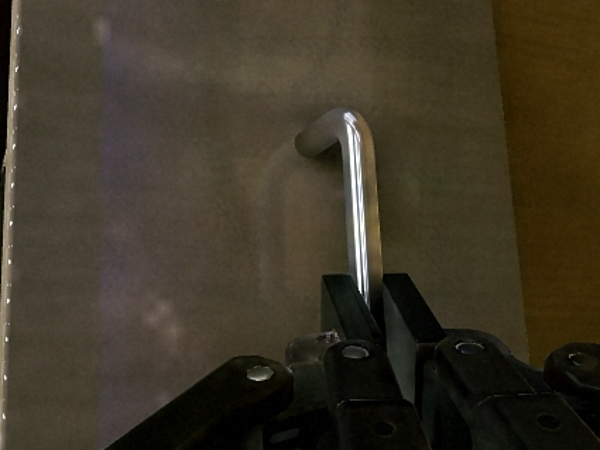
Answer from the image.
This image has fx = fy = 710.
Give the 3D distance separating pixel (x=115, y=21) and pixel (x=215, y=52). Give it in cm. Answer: My estimate is 2.8 centimetres.
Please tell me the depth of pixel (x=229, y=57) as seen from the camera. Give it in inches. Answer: Depth: 7.8 inches.
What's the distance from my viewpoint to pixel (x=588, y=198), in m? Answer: Maybe 0.333 metres.
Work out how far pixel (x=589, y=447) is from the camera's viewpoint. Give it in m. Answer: Its depth is about 0.096 metres.
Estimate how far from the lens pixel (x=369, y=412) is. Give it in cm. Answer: The depth is 10.3 centimetres.
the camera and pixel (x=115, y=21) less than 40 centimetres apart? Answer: yep
